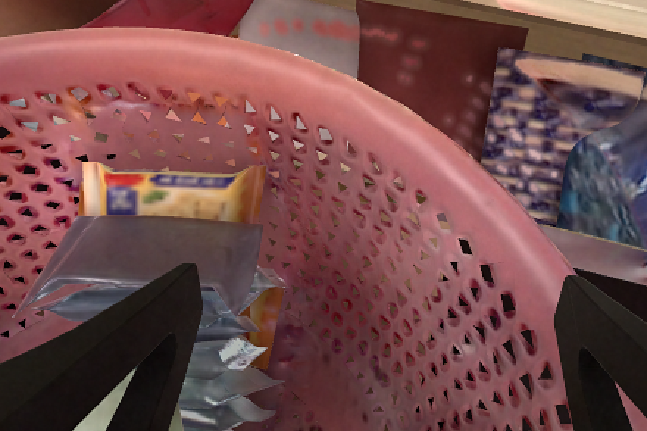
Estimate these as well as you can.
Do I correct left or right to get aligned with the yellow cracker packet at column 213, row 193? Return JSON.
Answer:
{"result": "left"}
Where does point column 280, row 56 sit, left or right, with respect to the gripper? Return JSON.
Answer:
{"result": "left"}
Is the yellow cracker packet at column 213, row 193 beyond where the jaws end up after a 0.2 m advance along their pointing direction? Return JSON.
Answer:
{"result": false}
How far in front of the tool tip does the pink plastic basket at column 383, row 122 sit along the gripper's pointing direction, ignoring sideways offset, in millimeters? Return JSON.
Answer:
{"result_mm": 102}
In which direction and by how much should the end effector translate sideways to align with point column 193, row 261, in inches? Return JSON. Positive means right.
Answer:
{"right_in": -3.1}
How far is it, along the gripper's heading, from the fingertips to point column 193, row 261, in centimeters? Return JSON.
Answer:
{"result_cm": 7.7}
